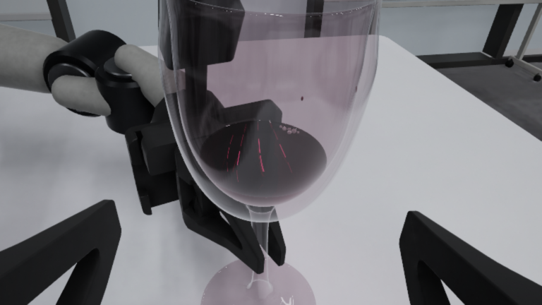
[request] What distance separates the surface at (65,254) from the camera in cm? Leave out the unit.
[reply] 8.8
[request] how far away is the surface at (102,139) from the camera in this shot
[cm] Leave out the unit.
[reply] 51.0
[request] distance camera the surface at (500,260)
[cm] Leave out the unit.
[reply] 36.3
[request] Verify: the surface at (85,84) has smaller depth from the camera than the surface at (505,162).
[reply] Yep
[request] Need depth of the surface at (526,294) from the camera. [cm] Leave out the unit.
[reply] 6.9
[request] Checking: how far is the surface at (0,49) from my camera right now in cm? Leave out the unit.
[reply] 32.3
